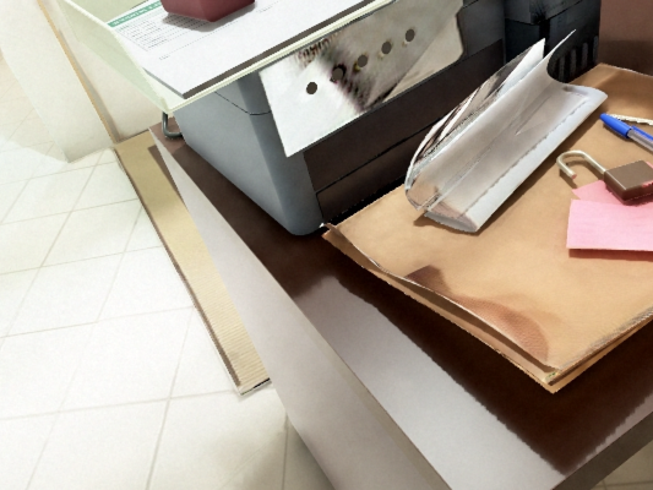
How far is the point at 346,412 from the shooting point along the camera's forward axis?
598 mm

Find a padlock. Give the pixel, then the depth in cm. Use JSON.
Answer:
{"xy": [625, 180], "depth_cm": 47.2}

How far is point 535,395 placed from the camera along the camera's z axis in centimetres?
40.9

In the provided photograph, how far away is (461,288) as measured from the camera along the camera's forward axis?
0.43 meters

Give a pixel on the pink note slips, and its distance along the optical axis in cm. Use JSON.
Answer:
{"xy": [587, 227], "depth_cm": 45.3}

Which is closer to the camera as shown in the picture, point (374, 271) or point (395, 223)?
point (374, 271)

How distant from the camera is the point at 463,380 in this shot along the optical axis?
16.96 inches

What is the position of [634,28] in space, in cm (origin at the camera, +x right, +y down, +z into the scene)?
(37.4, -26.3, 74.3)

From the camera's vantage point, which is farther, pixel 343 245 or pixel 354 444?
pixel 354 444

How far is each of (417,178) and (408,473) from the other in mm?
238

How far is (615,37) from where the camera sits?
738 millimetres

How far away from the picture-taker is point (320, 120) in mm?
532

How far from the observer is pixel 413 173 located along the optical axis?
1.667 ft

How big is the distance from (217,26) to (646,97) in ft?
1.32

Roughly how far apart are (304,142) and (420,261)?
15.1cm

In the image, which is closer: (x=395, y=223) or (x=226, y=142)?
(x=395, y=223)

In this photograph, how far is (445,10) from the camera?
554 mm

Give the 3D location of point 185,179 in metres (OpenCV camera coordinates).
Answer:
(-0.180, -0.084, 0.773)

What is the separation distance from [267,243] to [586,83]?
1.175 ft

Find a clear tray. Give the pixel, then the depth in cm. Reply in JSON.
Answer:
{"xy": [98, 39], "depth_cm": 52.5}
